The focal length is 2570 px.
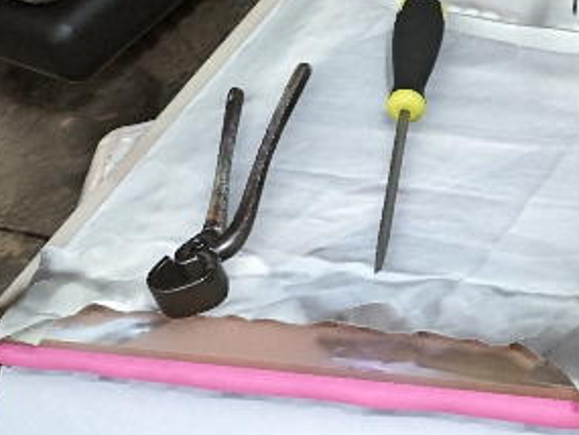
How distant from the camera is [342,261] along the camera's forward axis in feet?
5.319

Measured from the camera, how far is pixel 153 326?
5.409 feet

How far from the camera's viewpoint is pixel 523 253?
5.114 ft

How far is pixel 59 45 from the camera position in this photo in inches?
81.70

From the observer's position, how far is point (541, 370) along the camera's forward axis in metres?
1.474

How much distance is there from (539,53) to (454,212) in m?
0.158

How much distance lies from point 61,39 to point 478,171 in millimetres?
542

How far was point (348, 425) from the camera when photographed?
5.100ft

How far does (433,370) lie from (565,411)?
0.093 metres

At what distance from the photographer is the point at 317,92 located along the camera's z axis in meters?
1.780

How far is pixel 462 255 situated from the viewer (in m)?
1.580

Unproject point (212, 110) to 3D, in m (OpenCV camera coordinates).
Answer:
(-0.054, -0.075, 1.810)

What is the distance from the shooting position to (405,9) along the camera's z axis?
1.757 m

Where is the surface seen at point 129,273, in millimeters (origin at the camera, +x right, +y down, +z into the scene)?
(-106, 37, 1698)

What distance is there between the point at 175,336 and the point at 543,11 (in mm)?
346

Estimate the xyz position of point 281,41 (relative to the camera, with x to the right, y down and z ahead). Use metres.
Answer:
(-0.006, -0.126, 1.848)
